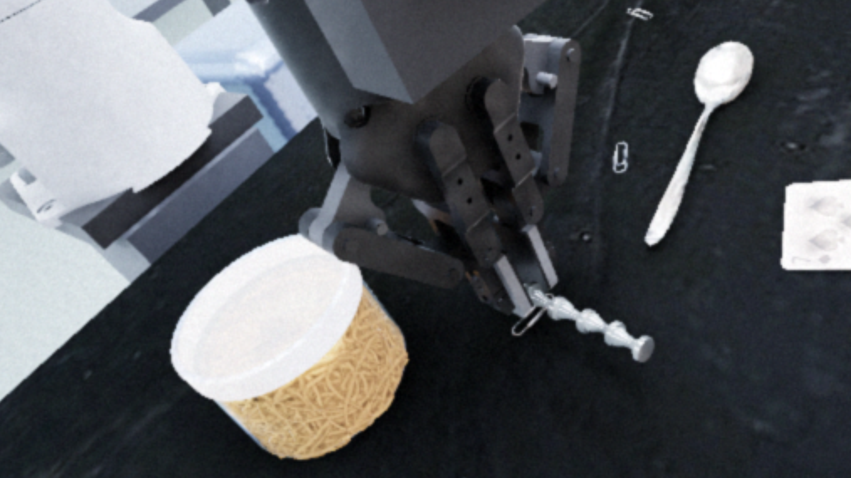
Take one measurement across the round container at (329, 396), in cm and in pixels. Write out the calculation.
Actual size ~ 7.9 cm
Opposite edges: (255, 440), (397, 327)
Size in pixels = sqrt((397 - 255)**2 + (440 - 327)**2) = 181 px
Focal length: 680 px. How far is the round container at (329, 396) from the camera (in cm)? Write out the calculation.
Depth = focal length * actual size / size in pixels = 680 * 7.9 / 181 = 29.7 cm
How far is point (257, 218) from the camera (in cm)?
47.5
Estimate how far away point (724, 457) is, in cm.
24.5
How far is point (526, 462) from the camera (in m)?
0.27
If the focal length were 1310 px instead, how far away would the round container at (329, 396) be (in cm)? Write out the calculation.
Depth = focal length * actual size / size in pixels = 1310 * 7.9 / 181 = 57.2 cm
